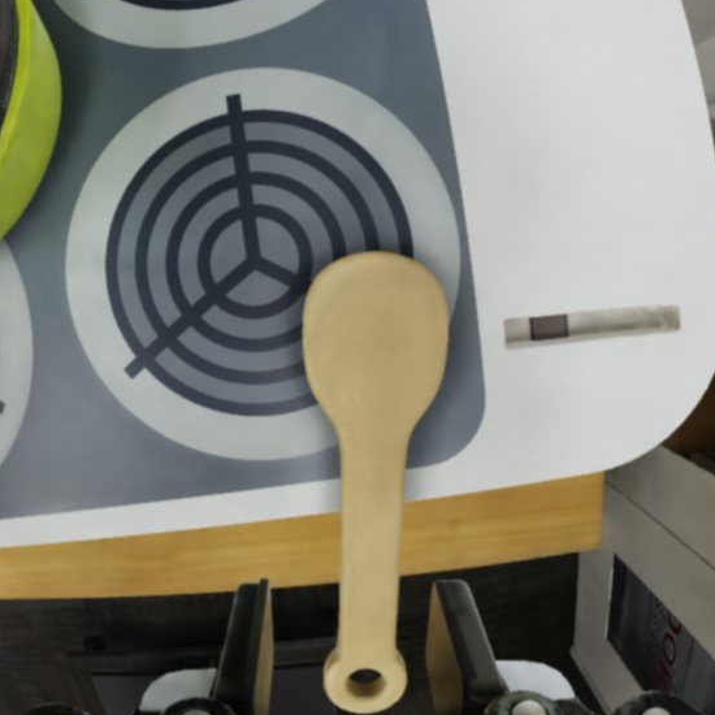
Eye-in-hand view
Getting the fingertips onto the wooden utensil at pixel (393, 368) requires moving 1.3 cm right, 4.5 cm up and 5.3 cm forward.
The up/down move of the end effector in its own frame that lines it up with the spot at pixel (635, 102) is 13.1 cm up.
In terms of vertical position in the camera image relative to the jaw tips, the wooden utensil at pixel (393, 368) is further up.
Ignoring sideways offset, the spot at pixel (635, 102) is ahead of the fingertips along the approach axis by 6.6 cm.
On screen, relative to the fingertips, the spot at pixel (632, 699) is lower.
